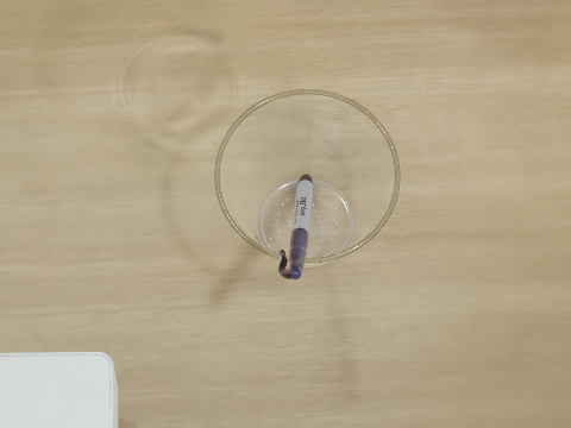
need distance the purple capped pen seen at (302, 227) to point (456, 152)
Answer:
approximately 13cm
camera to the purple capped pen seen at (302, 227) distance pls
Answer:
approximately 152cm
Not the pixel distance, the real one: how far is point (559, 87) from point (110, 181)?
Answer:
approximately 25cm
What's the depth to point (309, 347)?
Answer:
approximately 158cm
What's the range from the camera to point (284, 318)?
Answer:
approximately 158cm
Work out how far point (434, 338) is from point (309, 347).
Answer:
approximately 7cm
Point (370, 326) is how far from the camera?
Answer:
approximately 158cm
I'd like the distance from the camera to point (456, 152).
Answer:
approximately 162cm
